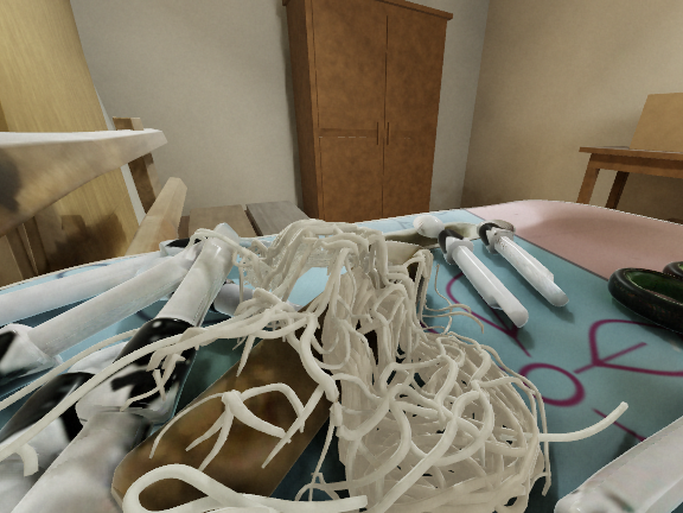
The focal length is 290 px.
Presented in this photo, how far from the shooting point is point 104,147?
45.9 cm

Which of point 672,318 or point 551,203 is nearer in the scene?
point 672,318

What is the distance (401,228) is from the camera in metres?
0.181

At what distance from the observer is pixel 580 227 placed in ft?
0.570

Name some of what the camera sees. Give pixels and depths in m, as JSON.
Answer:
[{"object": "jointed puppet limb", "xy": [663, 463], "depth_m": 0.039}]

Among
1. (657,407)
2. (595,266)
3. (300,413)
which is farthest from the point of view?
(595,266)

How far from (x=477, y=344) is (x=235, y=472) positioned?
52 mm

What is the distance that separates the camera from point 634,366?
68 mm

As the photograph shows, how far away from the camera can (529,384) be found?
5.8 centimetres

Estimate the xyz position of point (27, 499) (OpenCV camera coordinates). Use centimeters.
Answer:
(-3.9, 3.1, 4.4)

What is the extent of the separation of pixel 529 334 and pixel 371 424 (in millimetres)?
68

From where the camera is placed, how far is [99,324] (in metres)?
0.083

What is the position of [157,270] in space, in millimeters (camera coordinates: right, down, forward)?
(-49, 4, 89)

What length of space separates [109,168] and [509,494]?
0.532 metres

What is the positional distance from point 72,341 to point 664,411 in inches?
5.63

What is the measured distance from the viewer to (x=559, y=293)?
0.299ft

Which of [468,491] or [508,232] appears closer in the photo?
[468,491]

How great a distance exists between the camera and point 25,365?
75 mm
